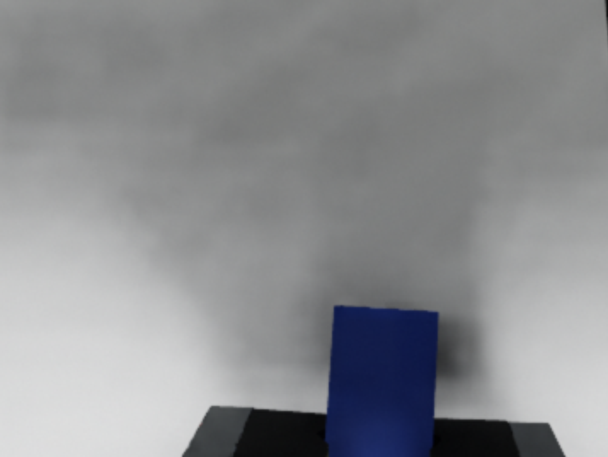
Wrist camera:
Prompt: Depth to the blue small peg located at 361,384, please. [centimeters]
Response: 8.2 centimeters.

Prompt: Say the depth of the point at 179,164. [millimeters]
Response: 114 millimeters.

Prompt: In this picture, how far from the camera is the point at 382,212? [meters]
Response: 0.110 meters.

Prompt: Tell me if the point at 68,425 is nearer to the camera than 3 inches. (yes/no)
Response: No.

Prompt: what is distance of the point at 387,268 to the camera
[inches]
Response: 4.3 inches.

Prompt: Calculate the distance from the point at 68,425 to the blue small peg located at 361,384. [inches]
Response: 2.0 inches.

